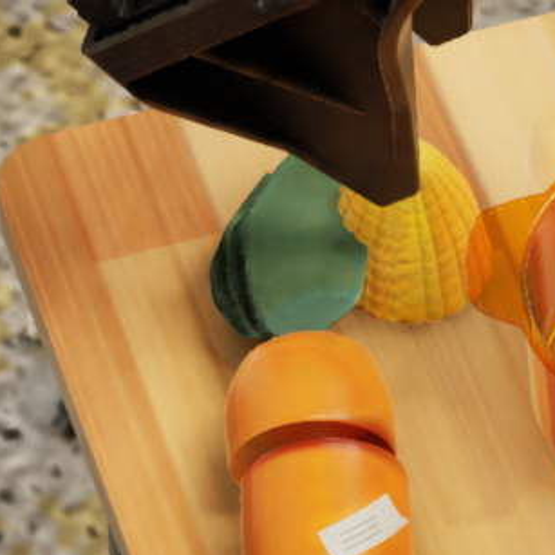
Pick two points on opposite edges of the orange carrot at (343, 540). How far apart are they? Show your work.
Actual span ≈ 3.5 cm
Edge pixels: (242, 547), (411, 536)
Span in pixels = √((411 − 242)² + (547 − 536)²) = 169 px
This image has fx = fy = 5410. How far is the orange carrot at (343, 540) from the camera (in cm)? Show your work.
Distance from the camera = focal length × actual span ÷ span in pixels = 5410 × 3.5 ÷ 169 = 112.0 cm
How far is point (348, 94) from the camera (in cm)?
113.4
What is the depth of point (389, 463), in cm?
113.7
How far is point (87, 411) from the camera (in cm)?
118.0
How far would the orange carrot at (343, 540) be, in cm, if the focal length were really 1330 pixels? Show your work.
Distance from the camera = focal length × actual span ÷ span in pixels = 1330 × 3.5 ÷ 169 = 27.5 cm
